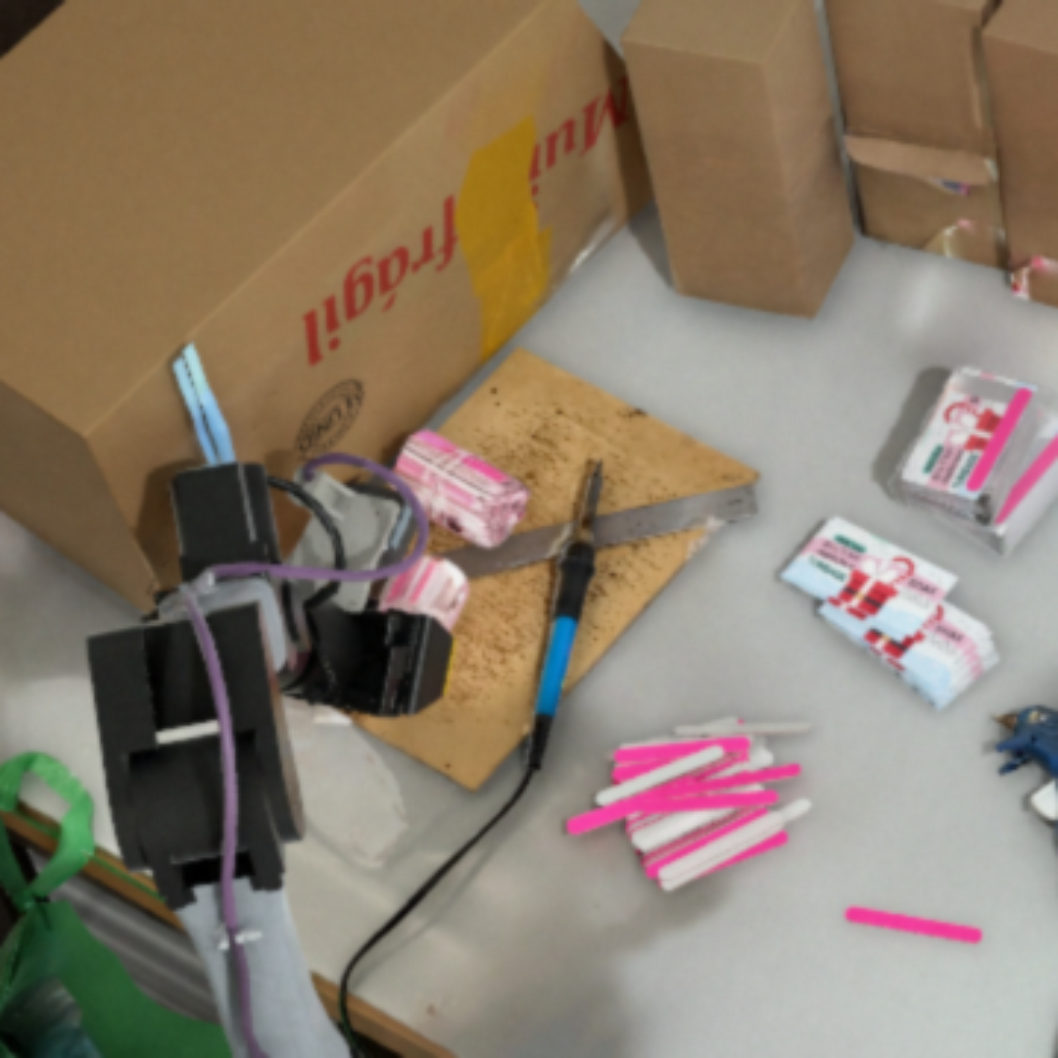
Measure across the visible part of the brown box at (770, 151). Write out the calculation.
True size ~ 12.0 cm
Edges: (650, 173), (837, 140)
Size in the image = sqrt((837 - 650)**2 + (173 - 140)**2) = 190 px
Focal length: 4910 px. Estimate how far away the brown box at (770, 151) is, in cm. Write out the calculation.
Depth = focal length * true size / size in the image = 4910 * 12.0 / 190 = 310.1 cm
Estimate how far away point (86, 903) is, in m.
3.879
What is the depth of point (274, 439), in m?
2.941
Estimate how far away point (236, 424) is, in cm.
290.4
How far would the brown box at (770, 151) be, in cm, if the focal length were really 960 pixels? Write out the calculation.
Depth = focal length * true size / size in the image = 960 * 12.0 / 190 = 60.6 cm
